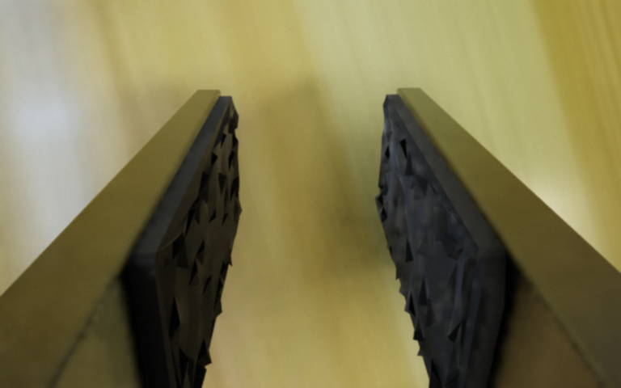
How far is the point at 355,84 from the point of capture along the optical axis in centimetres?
12.4

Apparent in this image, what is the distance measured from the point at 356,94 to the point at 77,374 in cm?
10.2

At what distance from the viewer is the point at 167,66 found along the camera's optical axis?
0.123 m

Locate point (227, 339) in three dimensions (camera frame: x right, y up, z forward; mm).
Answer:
(-20, -35, 127)

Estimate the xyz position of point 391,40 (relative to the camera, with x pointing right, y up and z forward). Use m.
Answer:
(0.019, 0.036, 0.124)

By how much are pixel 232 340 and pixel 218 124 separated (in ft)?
0.233

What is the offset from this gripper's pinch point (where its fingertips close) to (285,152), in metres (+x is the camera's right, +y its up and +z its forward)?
(-0.006, 0.003, 0.033)

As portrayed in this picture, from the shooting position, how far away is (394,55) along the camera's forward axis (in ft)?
0.408

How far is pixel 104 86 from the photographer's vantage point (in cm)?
12.3

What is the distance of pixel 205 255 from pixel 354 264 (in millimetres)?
71

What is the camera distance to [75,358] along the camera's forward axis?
1.22 inches

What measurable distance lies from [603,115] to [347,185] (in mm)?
64

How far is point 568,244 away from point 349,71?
9.0 cm

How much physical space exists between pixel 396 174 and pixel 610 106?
0.080m

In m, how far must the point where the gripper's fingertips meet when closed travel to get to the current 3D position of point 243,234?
0.041

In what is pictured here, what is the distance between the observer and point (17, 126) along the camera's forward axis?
12.3cm

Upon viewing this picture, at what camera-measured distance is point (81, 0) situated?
12.2 cm

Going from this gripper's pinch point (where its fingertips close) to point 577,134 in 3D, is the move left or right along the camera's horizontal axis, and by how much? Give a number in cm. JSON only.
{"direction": "right", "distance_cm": 6.4}

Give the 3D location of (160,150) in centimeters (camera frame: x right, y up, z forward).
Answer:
(-1.7, 0.5, 6.0)

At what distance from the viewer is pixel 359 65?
12.4 cm

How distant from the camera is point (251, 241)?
0.413ft

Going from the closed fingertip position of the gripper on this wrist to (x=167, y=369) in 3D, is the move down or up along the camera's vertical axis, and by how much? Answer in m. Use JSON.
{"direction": "down", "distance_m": 0.021}
